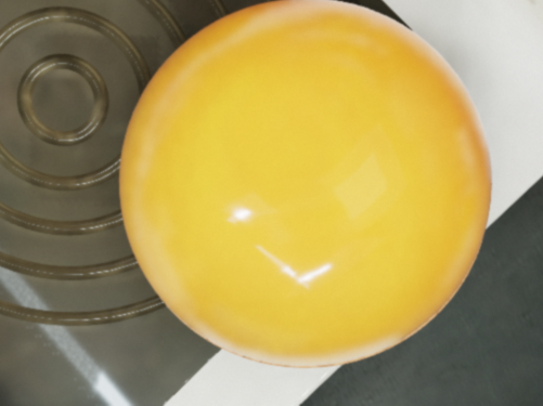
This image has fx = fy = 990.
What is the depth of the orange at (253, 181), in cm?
15.2
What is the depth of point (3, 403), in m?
0.21
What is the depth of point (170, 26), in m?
0.19
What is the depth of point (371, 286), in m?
0.14
